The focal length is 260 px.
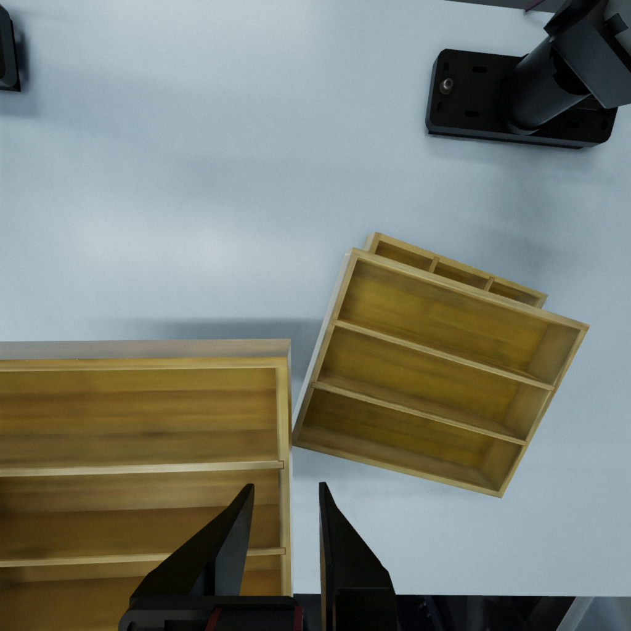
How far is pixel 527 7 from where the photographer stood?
265 mm

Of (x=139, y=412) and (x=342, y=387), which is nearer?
(x=139, y=412)

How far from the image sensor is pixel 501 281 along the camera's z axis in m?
0.284

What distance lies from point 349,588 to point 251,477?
130mm

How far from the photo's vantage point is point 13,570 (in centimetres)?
20.9

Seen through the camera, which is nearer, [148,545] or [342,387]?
[148,545]

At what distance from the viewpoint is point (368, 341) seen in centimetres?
28.6

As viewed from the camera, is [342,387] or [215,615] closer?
[215,615]

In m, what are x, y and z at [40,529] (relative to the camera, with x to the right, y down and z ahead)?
(-0.202, 0.157, 0.188)

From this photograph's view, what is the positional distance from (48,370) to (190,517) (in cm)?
14.6

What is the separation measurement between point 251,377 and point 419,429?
230 millimetres

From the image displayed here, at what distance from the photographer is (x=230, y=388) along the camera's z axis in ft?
0.624

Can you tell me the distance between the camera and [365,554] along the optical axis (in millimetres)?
111

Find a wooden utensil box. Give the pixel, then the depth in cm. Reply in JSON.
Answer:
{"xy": [410, 337], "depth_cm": 28.5}

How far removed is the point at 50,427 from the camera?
0.189m

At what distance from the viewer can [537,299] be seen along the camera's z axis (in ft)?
0.960

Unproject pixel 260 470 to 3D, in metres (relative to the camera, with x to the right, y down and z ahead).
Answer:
(-0.044, 0.123, 0.203)

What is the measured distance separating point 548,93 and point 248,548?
43.4 centimetres
